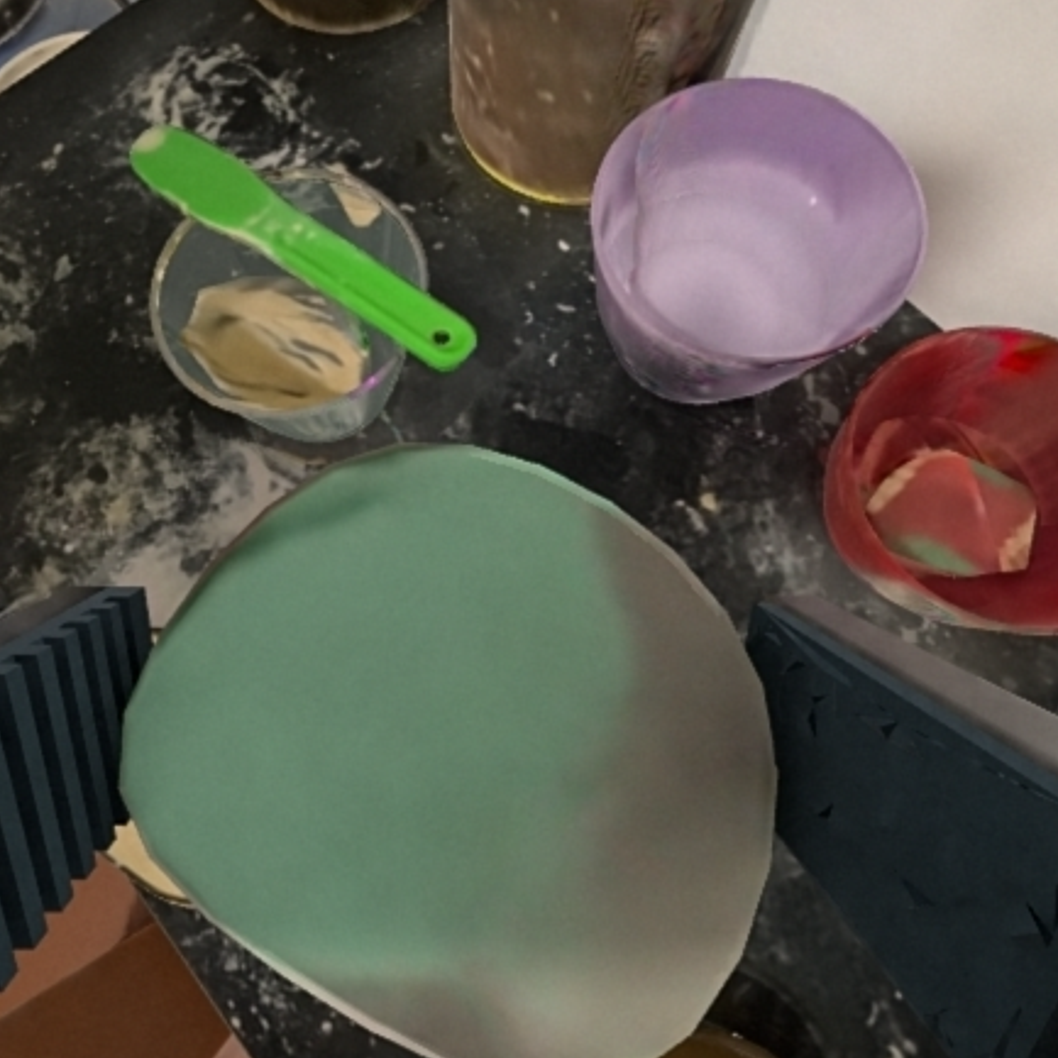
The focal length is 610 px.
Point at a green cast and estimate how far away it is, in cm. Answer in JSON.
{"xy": [401, 734], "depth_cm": 6.4}
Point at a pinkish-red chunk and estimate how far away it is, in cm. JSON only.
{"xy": [946, 514], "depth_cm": 21.3}
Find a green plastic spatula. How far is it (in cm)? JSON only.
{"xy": [260, 213], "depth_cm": 21.6}
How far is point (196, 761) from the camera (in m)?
0.063
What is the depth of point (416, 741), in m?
0.063
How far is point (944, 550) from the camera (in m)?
0.215
